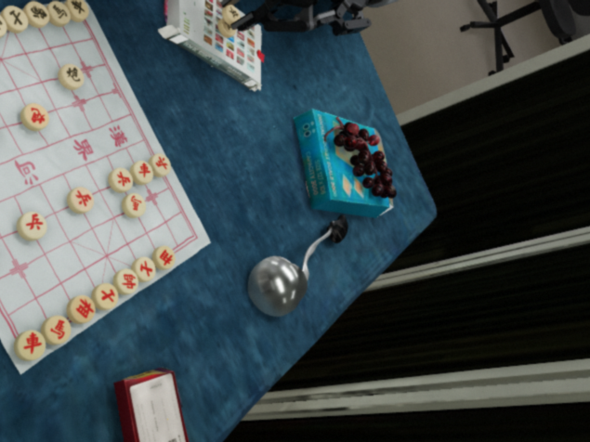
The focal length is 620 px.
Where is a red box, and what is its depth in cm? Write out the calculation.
Location: (150, 396)
Edge pixels: (119, 415), (181, 405)
Apparent span = √((181 - 119)² + (415 - 405)²) = 63 px
True span ≈ 6.2 cm
Depth = focal length · true span / apparent span = 620 · 6.2 / 63 = 61.0 cm
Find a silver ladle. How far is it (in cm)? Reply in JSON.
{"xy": [274, 279], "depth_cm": 73.1}
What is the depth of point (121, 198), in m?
0.640
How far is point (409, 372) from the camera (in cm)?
75.2
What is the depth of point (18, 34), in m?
0.601
